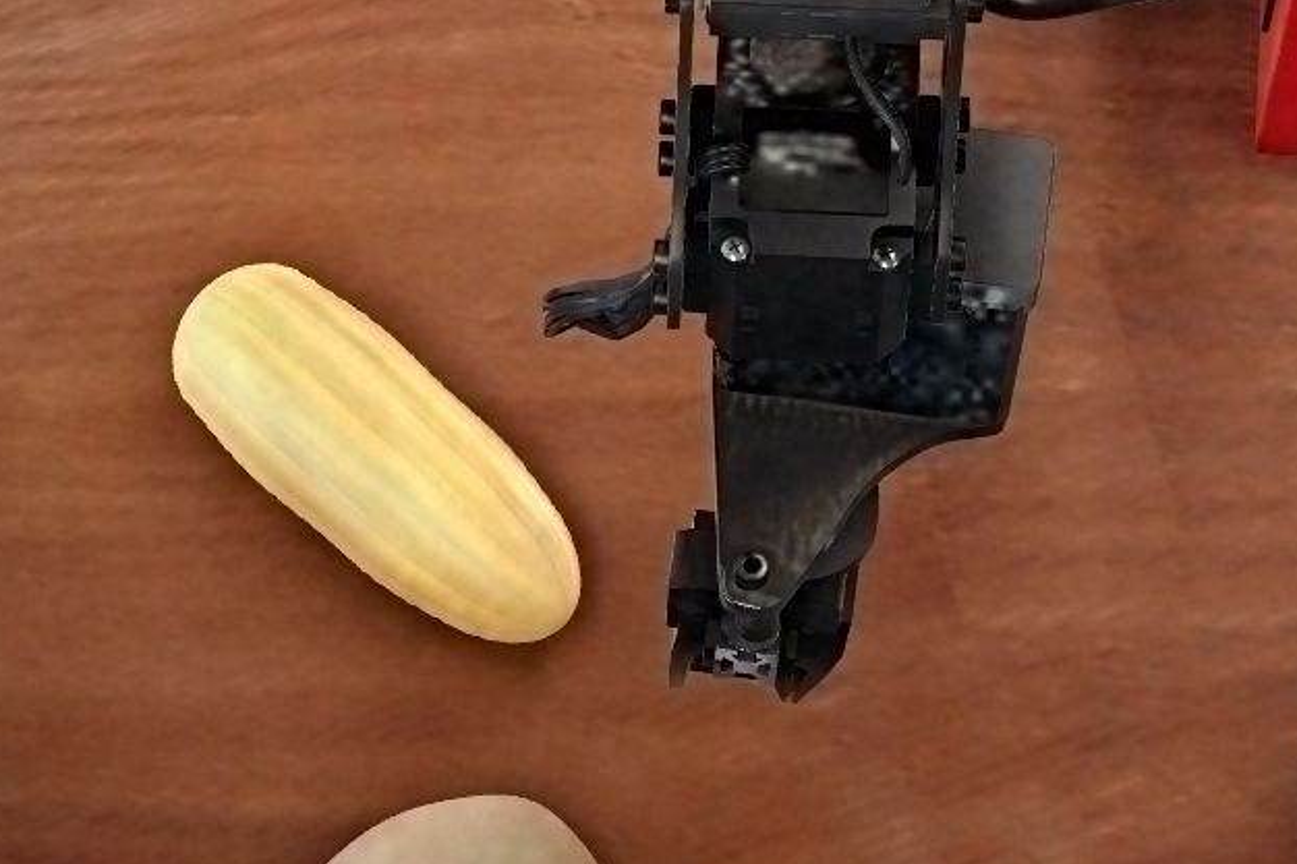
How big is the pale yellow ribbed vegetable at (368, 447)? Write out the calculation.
True size ≈ 8.7 cm
Edge pixels: (198, 296), (565, 622)
Apparent size = √((565 − 198)² + (622 − 296)²) = 491 px
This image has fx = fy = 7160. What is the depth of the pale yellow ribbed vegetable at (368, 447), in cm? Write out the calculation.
Depth = focal length × true size ÷ apparent size = 7160 × 8.7 ÷ 491 = 126.9 cm
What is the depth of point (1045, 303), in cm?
130.1
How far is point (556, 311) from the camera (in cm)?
107.4
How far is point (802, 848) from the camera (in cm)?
126.6
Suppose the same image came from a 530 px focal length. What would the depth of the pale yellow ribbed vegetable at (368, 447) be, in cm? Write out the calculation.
Depth = focal length × true size ÷ apparent size = 530 × 8.7 ÷ 491 = 9.4 cm
